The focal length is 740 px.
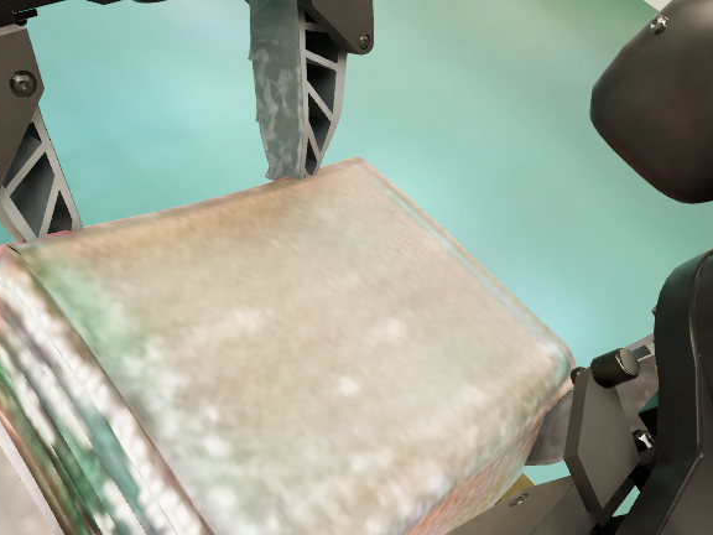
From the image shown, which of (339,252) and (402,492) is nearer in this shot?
(402,492)

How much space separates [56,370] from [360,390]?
0.073 metres

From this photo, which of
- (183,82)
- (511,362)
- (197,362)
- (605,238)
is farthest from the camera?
(605,238)

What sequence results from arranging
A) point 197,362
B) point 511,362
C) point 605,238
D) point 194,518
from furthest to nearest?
point 605,238, point 511,362, point 197,362, point 194,518

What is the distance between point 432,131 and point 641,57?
1.630 ft

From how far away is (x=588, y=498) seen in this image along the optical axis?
110 mm

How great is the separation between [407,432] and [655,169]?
0.088m

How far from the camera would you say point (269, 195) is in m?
0.231

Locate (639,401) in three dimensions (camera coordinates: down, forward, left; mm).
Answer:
(35, 197, -73)

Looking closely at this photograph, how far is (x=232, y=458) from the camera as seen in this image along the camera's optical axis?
157 mm

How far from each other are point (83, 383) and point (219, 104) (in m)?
0.390

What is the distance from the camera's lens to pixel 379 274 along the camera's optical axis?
0.722ft

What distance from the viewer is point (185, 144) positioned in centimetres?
48.1

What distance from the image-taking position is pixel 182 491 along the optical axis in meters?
0.151

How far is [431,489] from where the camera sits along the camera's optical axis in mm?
173

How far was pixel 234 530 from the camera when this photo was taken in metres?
0.146

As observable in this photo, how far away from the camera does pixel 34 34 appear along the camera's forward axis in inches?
19.83

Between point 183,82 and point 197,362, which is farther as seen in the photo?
point 183,82

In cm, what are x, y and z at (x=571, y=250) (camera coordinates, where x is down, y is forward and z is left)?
(-1.2, 56.0, -15.9)

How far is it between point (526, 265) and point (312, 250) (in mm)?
337

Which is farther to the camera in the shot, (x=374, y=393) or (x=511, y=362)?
(x=511, y=362)

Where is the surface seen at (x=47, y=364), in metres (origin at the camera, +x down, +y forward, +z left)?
(0.023, 0.172, 0.073)

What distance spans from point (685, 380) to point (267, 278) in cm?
11.4
